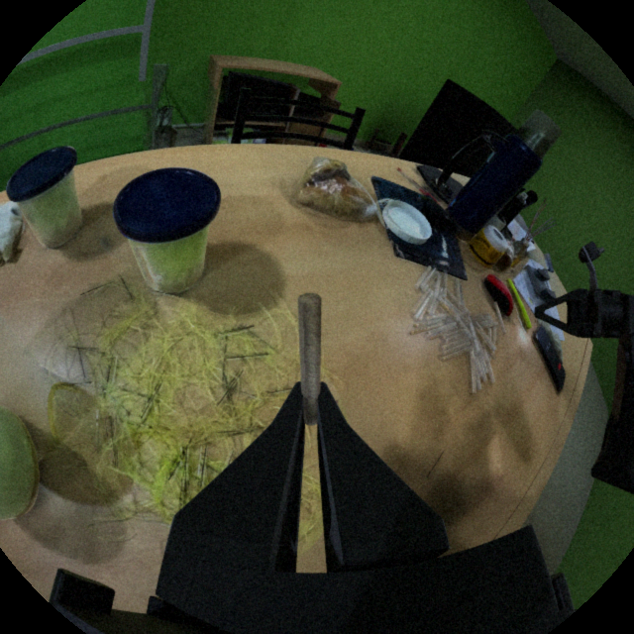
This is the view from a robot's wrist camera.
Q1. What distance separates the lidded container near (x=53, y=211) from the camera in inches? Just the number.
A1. 7.6

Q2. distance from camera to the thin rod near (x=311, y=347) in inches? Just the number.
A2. 3.2

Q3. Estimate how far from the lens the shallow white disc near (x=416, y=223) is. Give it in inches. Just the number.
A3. 18.8

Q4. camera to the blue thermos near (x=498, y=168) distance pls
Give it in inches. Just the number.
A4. 15.3

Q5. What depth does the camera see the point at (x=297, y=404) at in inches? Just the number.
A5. 3.3

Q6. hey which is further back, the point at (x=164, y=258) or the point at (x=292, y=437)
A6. point at (x=164, y=258)

